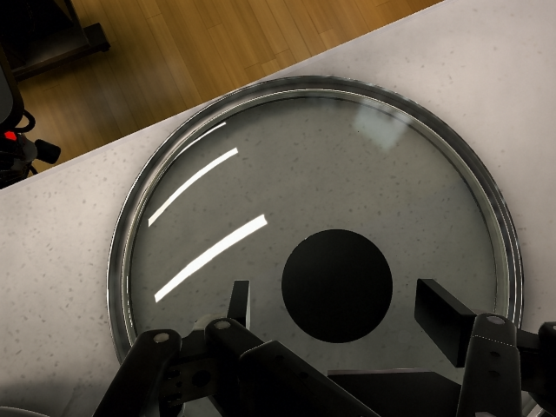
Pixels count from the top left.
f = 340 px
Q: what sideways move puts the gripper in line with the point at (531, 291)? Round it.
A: The TCP must translate sideways to align with the point at (531, 291), by 16 centimetres right.
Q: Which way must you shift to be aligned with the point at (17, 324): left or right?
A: For alignment with the point at (17, 324), the direction of travel is left.
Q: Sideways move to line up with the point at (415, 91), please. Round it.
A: I need to move sideways to line up with the point at (415, 91), and the move is 8 centimetres right.
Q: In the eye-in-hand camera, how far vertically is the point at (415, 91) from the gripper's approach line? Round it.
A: In the end effector's frame, the point at (415, 91)'s up/down displacement from the approach line is 11 centimetres up.
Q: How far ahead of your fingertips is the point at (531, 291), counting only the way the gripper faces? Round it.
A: The axial distance from the jaws to the point at (531, 291) is 6 centimetres.
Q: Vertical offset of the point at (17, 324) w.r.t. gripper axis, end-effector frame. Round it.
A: Viewed through the wrist-mounted camera, the point at (17, 324) is displaced vertically from the gripper's boresight by 5 centimetres down.
